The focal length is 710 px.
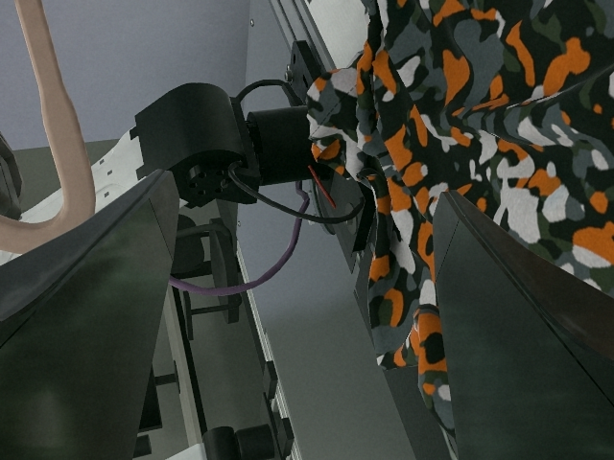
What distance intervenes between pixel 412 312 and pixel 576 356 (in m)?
0.403

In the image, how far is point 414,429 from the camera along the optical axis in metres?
0.519

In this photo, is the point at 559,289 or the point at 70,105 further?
the point at 70,105

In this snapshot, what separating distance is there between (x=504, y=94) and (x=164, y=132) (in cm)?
28.8

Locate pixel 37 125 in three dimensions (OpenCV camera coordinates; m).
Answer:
(-0.338, -0.132, 0.890)

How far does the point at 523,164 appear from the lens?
332mm

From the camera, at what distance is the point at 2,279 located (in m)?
0.089

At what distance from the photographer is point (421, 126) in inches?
16.80

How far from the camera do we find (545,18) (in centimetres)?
29.0

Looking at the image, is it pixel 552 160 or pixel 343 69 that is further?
pixel 343 69

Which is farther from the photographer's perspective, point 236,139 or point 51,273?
point 236,139

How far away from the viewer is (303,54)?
62.3 cm

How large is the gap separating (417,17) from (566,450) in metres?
0.371

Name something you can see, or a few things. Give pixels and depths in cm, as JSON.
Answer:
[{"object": "beige hanger", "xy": [52, 80], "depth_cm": 27.6}]

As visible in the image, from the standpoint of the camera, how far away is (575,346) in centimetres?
7.4

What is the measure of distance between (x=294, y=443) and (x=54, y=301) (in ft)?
3.077

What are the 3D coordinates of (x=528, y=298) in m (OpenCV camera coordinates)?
(0.028, 0.009, 0.089)

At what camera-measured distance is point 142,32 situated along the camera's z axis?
0.827 meters
